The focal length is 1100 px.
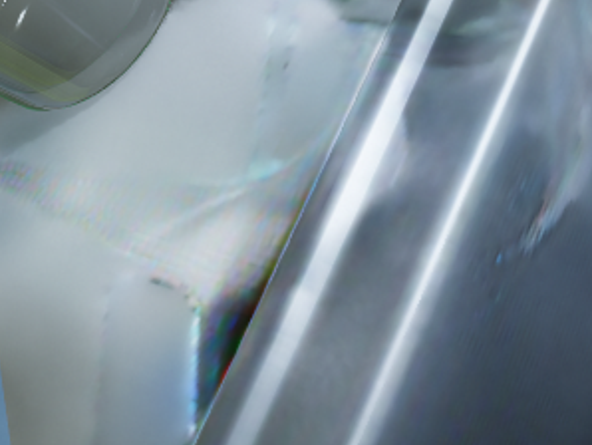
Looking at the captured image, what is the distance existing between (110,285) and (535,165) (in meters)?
0.10

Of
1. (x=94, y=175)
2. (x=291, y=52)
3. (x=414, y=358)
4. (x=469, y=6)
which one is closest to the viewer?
(x=414, y=358)

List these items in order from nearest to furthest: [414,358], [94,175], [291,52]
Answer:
[414,358] → [291,52] → [94,175]

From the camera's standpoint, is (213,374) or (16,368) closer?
(213,374)

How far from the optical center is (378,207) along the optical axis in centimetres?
21.7

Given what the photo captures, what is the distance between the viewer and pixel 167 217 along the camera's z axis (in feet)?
0.82

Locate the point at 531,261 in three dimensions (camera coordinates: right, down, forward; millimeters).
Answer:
(48, 8, 225)

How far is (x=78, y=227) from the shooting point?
26.7 centimetres

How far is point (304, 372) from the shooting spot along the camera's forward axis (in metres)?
0.21

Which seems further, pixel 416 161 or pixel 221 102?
pixel 221 102

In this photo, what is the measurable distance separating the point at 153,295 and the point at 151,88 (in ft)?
0.20

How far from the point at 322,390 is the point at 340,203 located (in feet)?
0.12

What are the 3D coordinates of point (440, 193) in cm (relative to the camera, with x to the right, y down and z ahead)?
(2.7, -0.6, 21.1)

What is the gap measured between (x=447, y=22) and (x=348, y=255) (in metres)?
0.05

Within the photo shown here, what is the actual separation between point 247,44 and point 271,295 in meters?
0.07

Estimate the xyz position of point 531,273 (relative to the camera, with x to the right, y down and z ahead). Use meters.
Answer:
(0.048, 0.010, 0.225)

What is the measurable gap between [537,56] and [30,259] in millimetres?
133

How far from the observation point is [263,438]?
20.9cm

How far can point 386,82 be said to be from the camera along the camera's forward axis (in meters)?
0.23

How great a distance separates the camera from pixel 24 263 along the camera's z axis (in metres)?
0.27

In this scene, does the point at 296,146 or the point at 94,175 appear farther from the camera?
the point at 94,175

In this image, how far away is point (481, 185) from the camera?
8.30 inches

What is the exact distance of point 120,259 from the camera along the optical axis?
25.4cm
